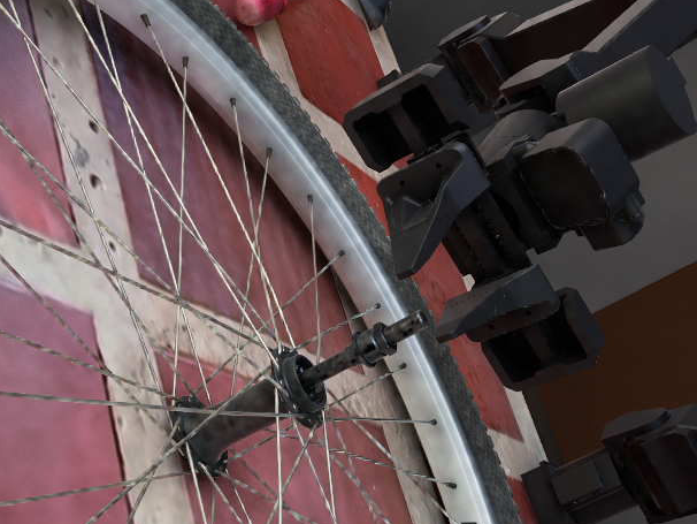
The estimated depth of the bicycle wheel seen at column 323, row 204 from the camera is 81 cm.
Taking depth into account, the red handled screwdriver seen at column 257, row 5 and the spot at pixel column 277, row 158 are 21 cm apart.
The distance from the camera to the spot at pixel column 361, row 256 is 82 cm.
Of the black axle seen at column 382, row 340 and the red handled screwdriver seen at column 257, row 5, the lower depth value goes to the black axle.
